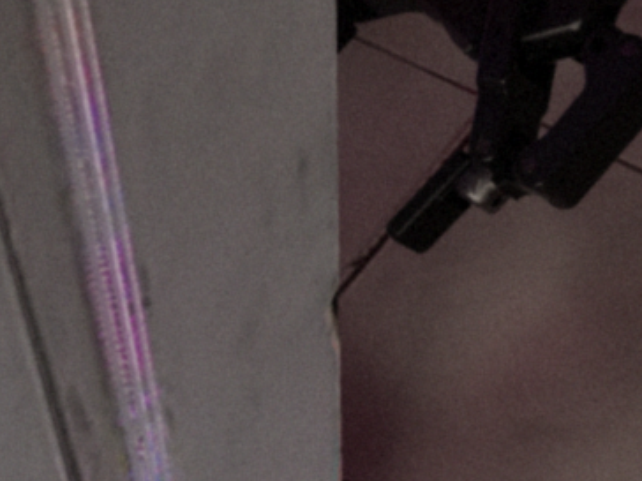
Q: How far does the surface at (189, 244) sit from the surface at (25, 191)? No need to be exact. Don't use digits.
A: Seven centimetres.
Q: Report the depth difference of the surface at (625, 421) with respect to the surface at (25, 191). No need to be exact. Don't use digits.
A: Forty-two centimetres.
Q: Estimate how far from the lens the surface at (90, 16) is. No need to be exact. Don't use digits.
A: Forty-five centimetres.
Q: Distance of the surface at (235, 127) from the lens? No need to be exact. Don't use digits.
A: Fifty-two centimetres.
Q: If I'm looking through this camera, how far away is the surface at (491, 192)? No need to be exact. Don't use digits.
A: Fifty-two centimetres.
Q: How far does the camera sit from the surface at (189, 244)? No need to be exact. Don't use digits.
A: Fifty-five centimetres.
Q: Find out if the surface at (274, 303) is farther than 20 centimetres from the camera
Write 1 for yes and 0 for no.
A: 1
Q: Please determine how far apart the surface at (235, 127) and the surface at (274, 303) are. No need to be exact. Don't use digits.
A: Eleven centimetres.
